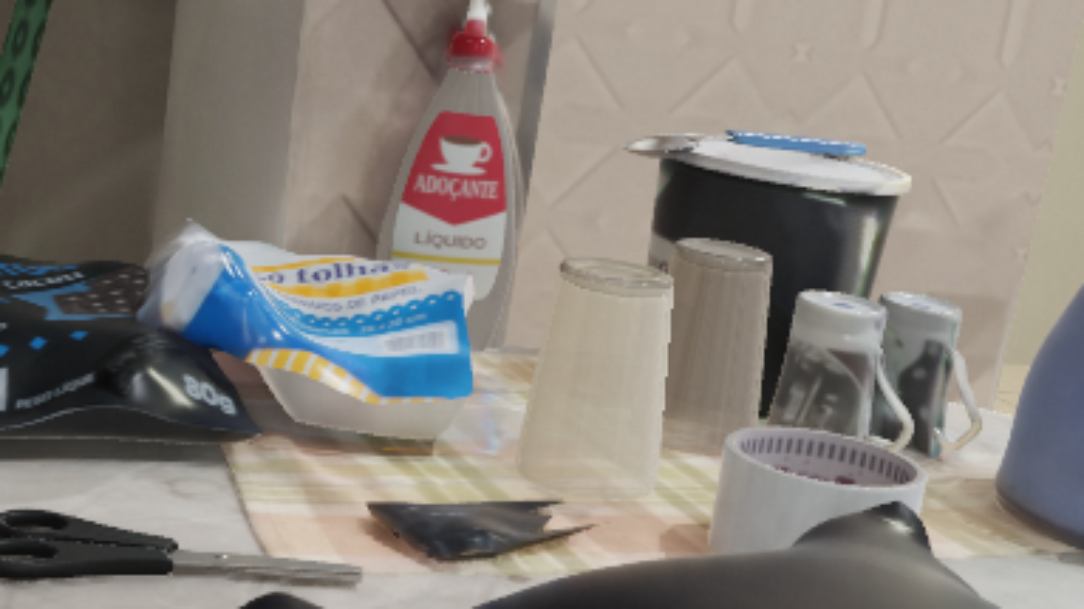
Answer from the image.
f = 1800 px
Before I do anything, I need to know how wide the translucent beige cup at (575, 383) is. Roughly is fine.
Answer:
Around 6 cm
Tell me how long the translucent beige cup at (575, 383) is, end to end. Roughly is fine.
Answer:
Around 11 cm
what is distance of the black handled scissors at (128, 550) to the camera
Roughly is fine.
Answer:
Around 67 cm
Tell me the distance from the viewpoint to the translucent beige cup at (575, 383). Roughly is fine.
Answer:
Around 82 cm
